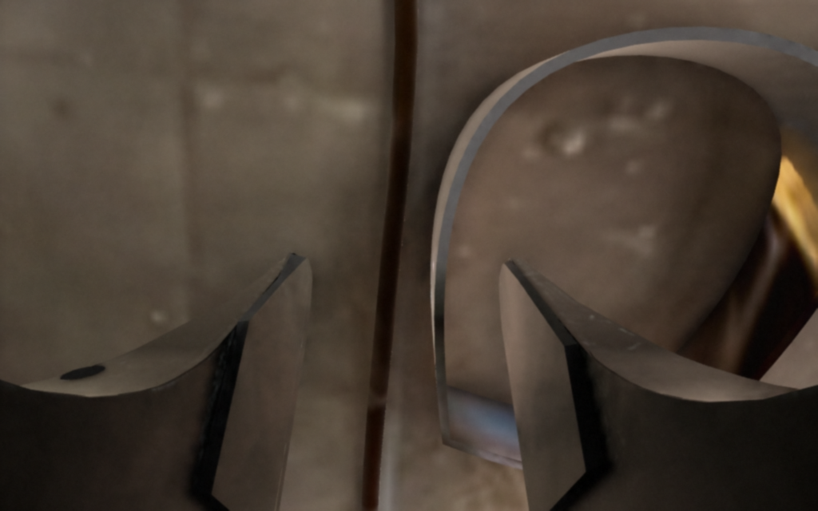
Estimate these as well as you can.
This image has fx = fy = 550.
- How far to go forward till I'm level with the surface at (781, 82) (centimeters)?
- roughly 3.0 cm
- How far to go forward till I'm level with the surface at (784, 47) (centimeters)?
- roughly 2.0 cm
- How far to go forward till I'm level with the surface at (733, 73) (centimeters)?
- roughly 4.1 cm
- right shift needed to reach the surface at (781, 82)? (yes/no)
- yes
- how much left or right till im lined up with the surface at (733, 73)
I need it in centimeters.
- 8.8 cm right
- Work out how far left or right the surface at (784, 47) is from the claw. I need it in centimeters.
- 8.1 cm right
